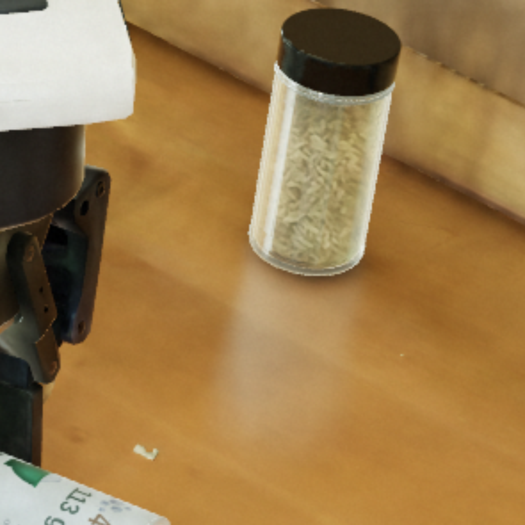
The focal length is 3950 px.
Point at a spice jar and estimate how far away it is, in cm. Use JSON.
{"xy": [289, 212], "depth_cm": 143.6}
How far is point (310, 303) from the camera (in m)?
1.44
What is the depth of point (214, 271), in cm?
144.6
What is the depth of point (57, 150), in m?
1.18
